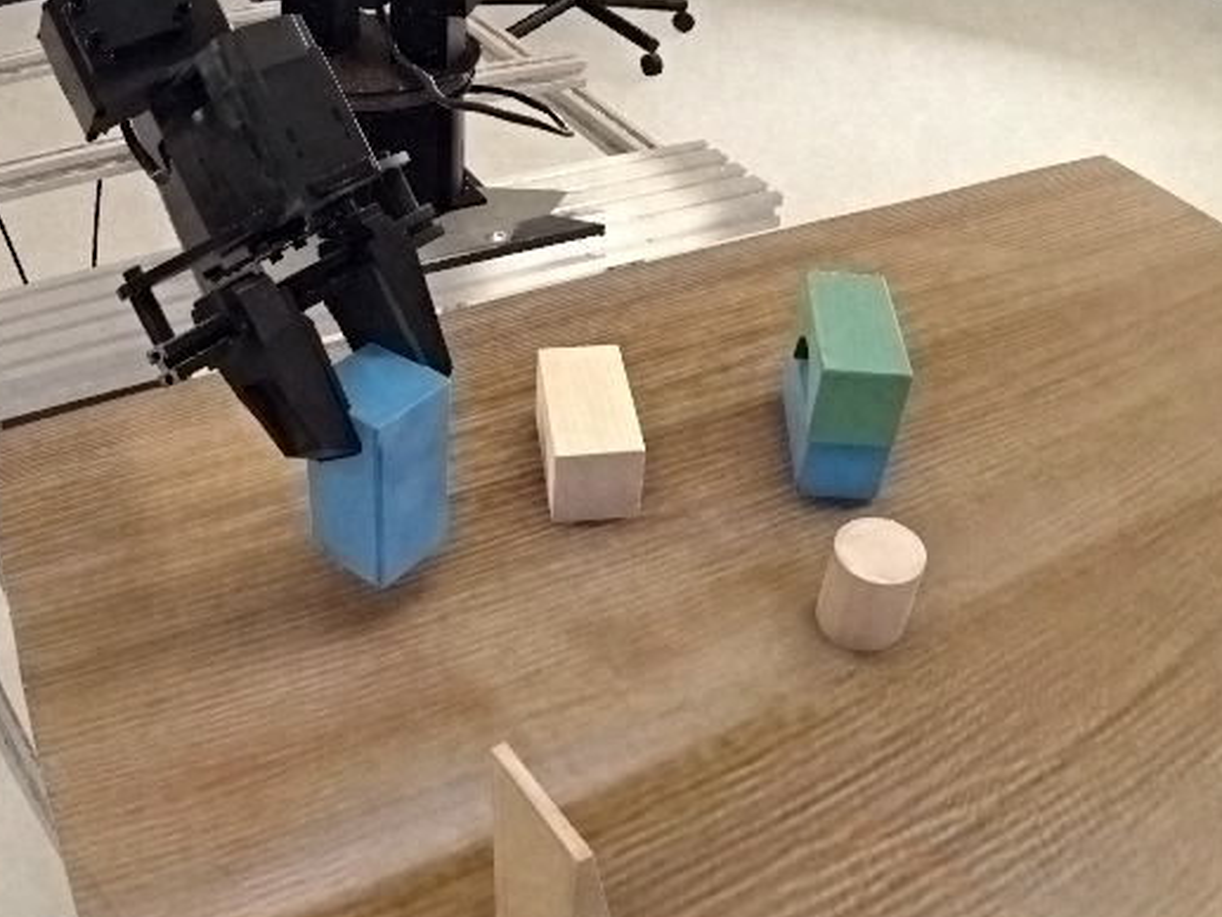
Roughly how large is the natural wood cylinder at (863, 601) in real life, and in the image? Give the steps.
Real span ≈ 4.1 cm
Edges: (848, 647), (890, 520)
Span in pixels = √((890 - 848)² + (647 - 520)²) = 134 px
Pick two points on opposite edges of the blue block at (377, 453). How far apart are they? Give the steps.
Real span ≈ 6.9 cm
Edges: (374, 585), (381, 347)
Span in pixels = √((381 - 374)² + (585 - 347)²) = 238 px
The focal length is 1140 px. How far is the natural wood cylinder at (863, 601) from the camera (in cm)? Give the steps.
Depth = focal length · real span / span in pixels = 1140 · 4.1 / 134 = 34.9 cm
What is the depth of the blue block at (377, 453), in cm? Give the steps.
Depth = focal length · real span / span in pixels = 1140 · 6.9 / 238 = 33.1 cm
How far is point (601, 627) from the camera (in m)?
0.341
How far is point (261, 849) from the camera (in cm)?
27.1
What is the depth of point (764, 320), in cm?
48.4
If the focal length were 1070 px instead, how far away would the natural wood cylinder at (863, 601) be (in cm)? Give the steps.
Depth = focal length · real span / span in pixels = 1070 · 4.1 / 134 = 32.7 cm
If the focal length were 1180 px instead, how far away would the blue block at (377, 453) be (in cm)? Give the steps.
Depth = focal length · real span / span in pixels = 1180 · 6.9 / 238 = 34.2 cm
